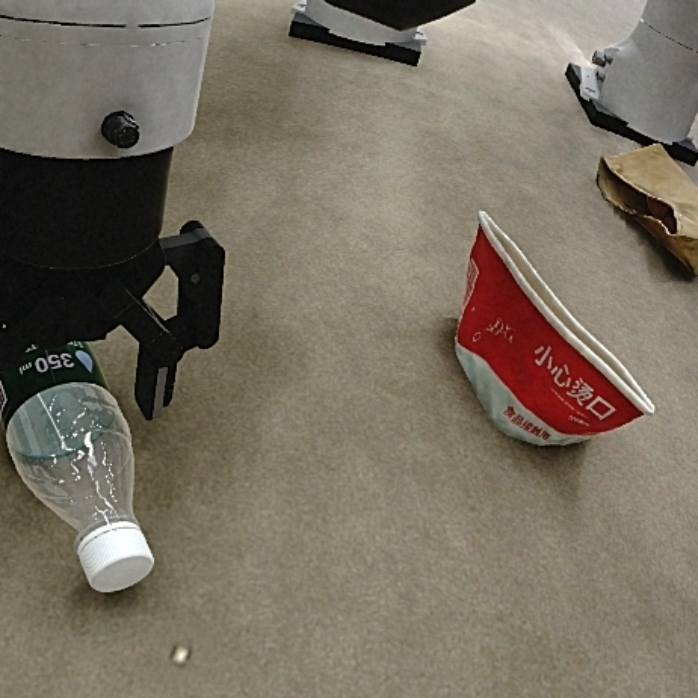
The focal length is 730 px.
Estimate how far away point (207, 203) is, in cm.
54.9
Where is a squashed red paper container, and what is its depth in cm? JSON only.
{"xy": [571, 396], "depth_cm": 40.3}
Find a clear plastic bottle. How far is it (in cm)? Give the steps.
Position in the image: (79, 470)
Edge pixels: (15, 463), (126, 423)
Size in pixels = √((126 − 15)² + (463 − 423)²) = 118 px
True size ≈ 5.6 cm
Depth = focal length × true size / size in pixels = 730 × 5.6 / 118 = 34.6 cm
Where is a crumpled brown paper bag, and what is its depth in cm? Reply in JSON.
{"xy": [679, 210], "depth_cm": 60.7}
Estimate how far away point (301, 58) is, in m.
0.786
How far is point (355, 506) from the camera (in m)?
0.390
